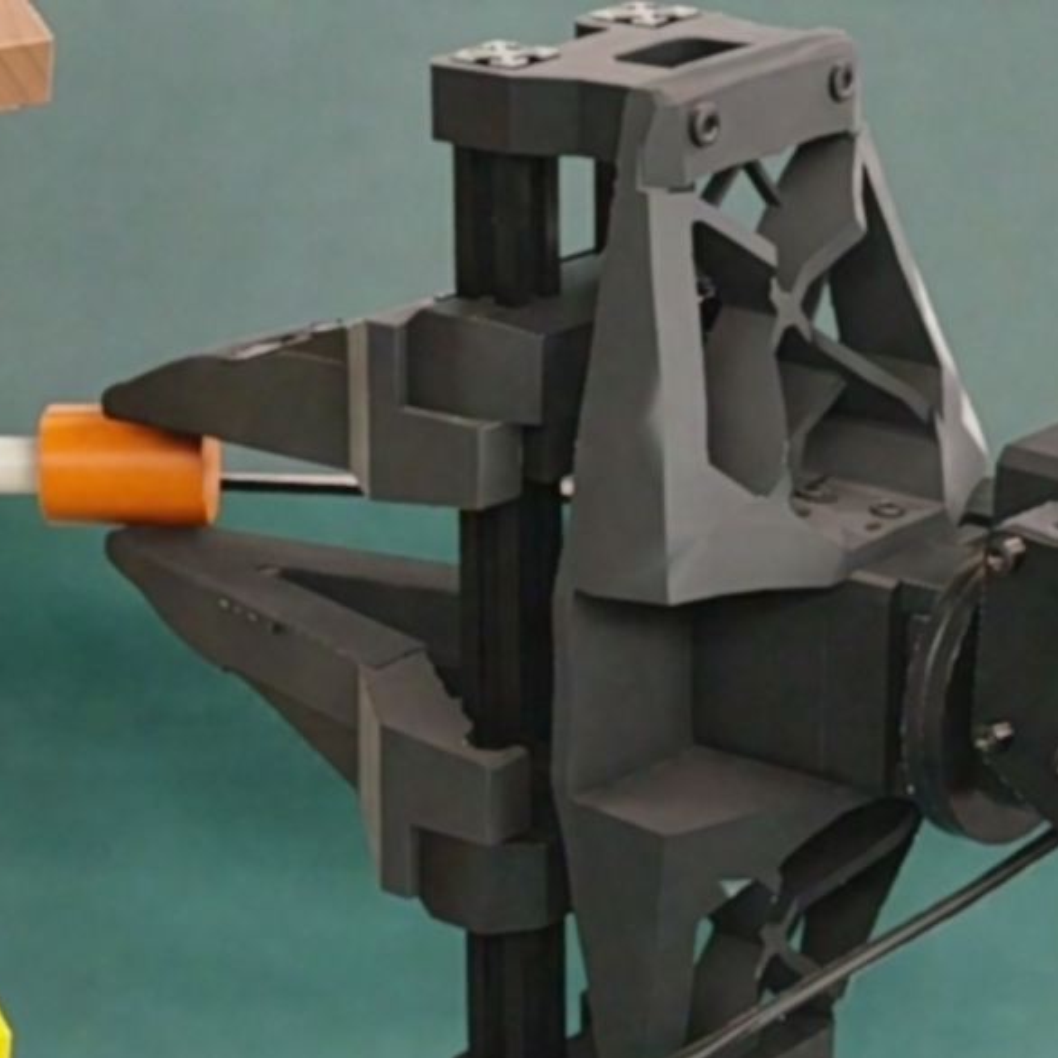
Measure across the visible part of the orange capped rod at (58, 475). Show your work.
Real size ≈ 1.7 cm
Opposite edges: (58, 406), (58, 525)
Size in the image = 525 - 406 = 119 px
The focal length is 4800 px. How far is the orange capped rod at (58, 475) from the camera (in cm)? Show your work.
Depth = focal length * real size / size in the image = 4800 * 1.7 / 119 = 68.6 cm
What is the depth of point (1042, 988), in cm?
80.9
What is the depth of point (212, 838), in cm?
82.2
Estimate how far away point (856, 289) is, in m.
0.63
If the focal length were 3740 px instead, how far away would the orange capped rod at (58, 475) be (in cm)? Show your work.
Depth = focal length * real size / size in the image = 3740 * 1.7 / 119 = 53.4 cm
